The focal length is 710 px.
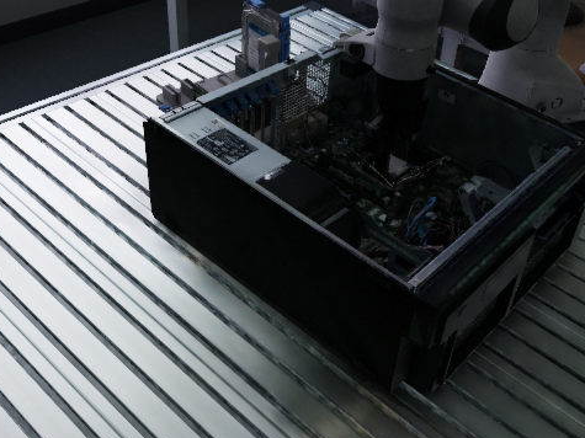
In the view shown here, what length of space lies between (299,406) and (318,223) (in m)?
0.204

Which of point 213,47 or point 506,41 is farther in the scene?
point 213,47

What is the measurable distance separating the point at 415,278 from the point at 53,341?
1.454 feet

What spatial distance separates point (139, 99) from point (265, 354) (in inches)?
23.36

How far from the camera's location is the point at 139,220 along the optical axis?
40.23 inches

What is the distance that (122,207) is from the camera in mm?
1042

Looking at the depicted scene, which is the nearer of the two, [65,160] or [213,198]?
[213,198]

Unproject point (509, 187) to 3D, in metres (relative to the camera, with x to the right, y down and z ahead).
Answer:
(0.332, -0.047, 1.057)

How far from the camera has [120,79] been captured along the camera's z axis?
1.325 meters

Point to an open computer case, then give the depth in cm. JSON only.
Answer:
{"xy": [361, 258], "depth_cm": 73.4}

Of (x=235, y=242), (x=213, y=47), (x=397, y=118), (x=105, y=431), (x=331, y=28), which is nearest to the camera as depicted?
(x=105, y=431)

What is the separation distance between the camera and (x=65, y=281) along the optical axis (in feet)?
3.052

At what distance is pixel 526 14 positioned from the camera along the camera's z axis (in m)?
0.867

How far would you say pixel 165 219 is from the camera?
3.282 feet

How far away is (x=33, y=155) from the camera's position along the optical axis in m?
1.124

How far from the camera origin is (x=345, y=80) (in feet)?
3.793

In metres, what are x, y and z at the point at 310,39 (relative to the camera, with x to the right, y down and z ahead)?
(0.038, -0.379, 1.474)

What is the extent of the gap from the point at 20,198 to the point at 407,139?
22.47 inches
